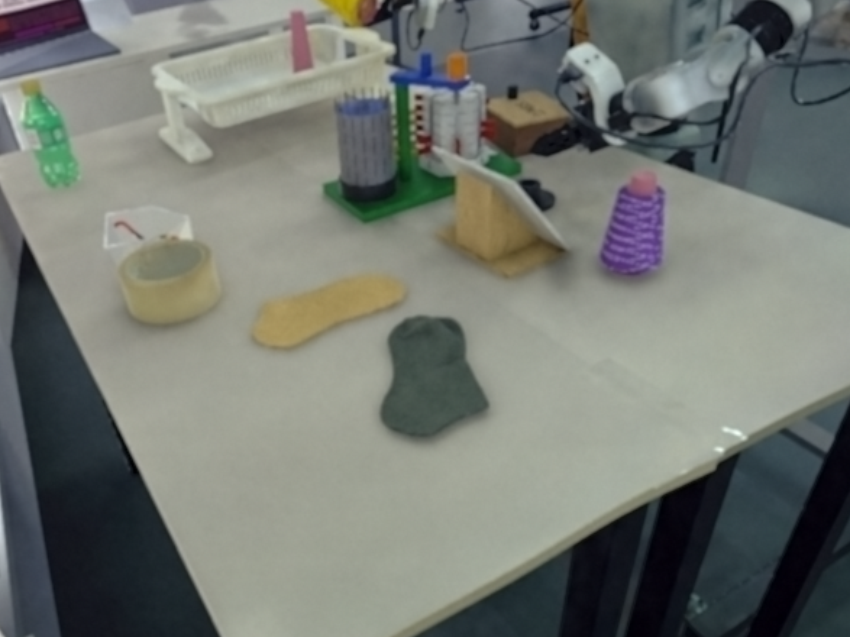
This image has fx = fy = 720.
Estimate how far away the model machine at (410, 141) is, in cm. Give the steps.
Physical size ≈ 16.8 cm
Edges: (389, 75), (430, 202)
Apparent size = √((430 − 389)² + (202 − 75)²) = 133 px
Depth = focal length × physical size / apparent size = 720 × 16.8 / 133 = 90.9 cm
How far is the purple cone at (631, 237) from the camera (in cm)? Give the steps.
Physical size ≈ 10.4 cm
Edges: (629, 274), (636, 172)
Apparent size = √((636 − 629)² + (274 − 172)²) = 102 px
Depth = focal length × physical size / apparent size = 720 × 10.4 / 102 = 73.4 cm
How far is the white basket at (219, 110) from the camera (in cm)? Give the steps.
Physical size ≈ 37.4 cm
Edges: (166, 115), (383, 61)
Apparent size = √((383 − 166)² + (115 − 61)²) = 224 px
Depth = focal length × physical size / apparent size = 720 × 37.4 / 224 = 120.2 cm
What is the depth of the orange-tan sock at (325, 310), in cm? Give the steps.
Physical size ≈ 17.7 cm
Edges: (252, 332), (403, 287)
Apparent size = √((403 − 252)² + (332 − 287)²) = 158 px
Depth = focal length × physical size / apparent size = 720 × 17.7 / 158 = 80.7 cm
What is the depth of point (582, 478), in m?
0.563
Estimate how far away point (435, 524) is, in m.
0.543
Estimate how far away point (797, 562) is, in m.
0.952
